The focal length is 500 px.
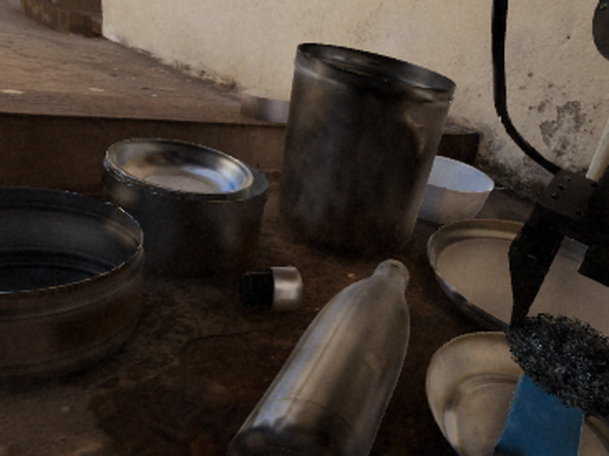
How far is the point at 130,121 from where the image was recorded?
1.826 feet

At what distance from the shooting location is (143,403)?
30.9 cm

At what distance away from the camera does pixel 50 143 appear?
1.718 feet

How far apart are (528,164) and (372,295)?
1.971 ft

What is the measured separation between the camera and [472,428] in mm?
327

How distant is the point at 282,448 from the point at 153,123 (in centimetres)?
42.9

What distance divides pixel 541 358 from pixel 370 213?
0.926 ft

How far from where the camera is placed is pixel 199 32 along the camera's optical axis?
69.76 inches

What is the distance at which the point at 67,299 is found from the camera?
0.980 ft

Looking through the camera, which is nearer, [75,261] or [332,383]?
[332,383]

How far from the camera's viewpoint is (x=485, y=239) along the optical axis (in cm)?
64.3

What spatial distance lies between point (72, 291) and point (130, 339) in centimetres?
7.8

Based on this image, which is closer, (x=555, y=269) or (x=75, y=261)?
(x=75, y=261)

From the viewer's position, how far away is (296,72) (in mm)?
525

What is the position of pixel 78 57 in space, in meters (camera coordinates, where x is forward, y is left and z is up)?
(1.868, 0.732, 0.556)

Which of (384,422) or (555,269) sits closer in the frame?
(384,422)

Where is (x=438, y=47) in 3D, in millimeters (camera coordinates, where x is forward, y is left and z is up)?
(950, -257, 333)
